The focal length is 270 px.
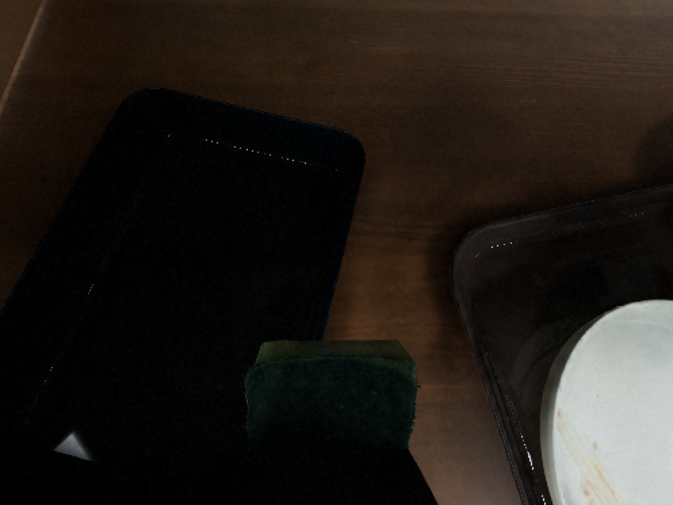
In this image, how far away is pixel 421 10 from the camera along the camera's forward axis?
26.9 cm

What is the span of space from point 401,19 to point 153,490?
0.447 m

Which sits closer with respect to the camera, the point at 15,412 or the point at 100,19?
the point at 15,412

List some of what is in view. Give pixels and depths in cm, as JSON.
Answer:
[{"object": "green sponge", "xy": [318, 401], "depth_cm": 8.4}]

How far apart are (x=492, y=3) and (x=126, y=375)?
0.492m

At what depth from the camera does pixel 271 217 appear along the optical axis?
21.7 cm

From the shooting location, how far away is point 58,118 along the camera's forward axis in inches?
9.11

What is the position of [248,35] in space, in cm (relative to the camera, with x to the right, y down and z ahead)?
(-9.1, -22.5, 25.5)

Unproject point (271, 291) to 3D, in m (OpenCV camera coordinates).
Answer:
(-0.050, 0.027, 0.206)

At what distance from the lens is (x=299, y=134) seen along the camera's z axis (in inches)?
7.84

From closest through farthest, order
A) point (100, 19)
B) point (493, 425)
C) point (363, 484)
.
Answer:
point (363, 484)
point (493, 425)
point (100, 19)

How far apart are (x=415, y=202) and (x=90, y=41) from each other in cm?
35.4

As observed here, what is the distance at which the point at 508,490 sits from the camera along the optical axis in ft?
0.626

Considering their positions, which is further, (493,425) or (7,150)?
(7,150)

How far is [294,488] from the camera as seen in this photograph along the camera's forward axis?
84 millimetres

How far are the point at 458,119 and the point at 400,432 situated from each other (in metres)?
0.260

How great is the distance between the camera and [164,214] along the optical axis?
215 mm

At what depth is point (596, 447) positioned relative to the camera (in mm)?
169
